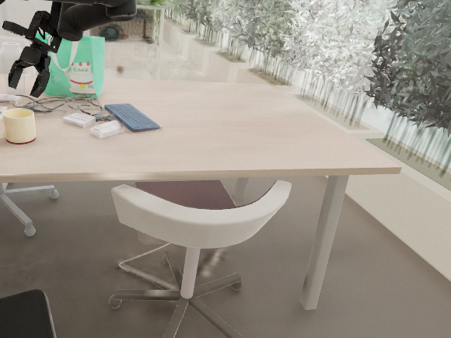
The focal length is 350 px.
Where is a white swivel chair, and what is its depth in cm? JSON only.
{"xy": [166, 220], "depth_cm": 96.6}
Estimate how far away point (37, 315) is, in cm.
115.9
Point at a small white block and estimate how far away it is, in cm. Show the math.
Position in the image: (112, 128)
Edges: (92, 133), (121, 125)
Size in the image = √((121 - 92)² + (133 - 125)²) = 30 px
True size ≈ 11.2 cm
Depth = focal length · true size / size in the image = 350 · 11.2 / 30 = 130.7 cm
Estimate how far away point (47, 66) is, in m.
1.07
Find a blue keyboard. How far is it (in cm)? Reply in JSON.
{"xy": [125, 116], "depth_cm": 139.0}
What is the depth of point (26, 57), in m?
1.08
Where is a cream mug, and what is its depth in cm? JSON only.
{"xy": [16, 123], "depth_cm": 109.0}
